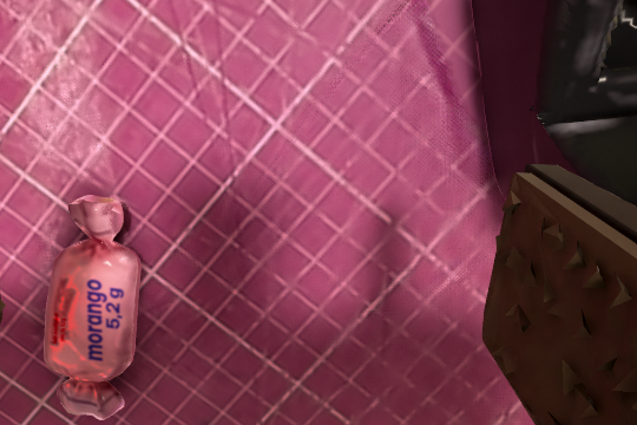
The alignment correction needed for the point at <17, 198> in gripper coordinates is 2.4 in left and 0.7 in down.
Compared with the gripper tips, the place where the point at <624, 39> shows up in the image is higher.
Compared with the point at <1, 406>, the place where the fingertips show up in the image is higher.
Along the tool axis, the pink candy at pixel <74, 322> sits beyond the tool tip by 2.1 in.
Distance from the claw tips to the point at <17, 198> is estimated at 3.7 in.
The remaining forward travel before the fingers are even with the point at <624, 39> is 2.2 in.
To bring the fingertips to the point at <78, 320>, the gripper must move 1.7 in left, 1.7 in down and 2.1 in forward.
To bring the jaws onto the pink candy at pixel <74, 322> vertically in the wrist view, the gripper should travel 1.7 in down.
